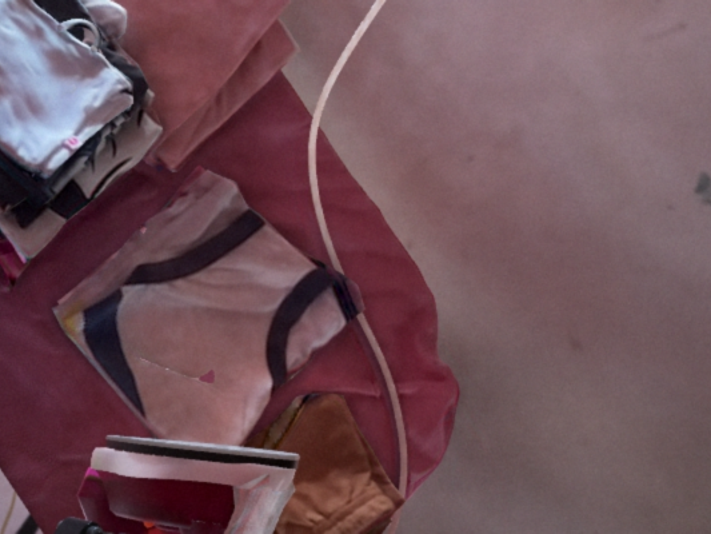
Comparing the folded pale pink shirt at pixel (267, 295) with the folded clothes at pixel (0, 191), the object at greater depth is the folded pale pink shirt.
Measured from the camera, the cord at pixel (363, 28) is 121 centimetres away.
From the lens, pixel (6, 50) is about 114 centimetres away.
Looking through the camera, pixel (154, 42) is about 126 centimetres away.
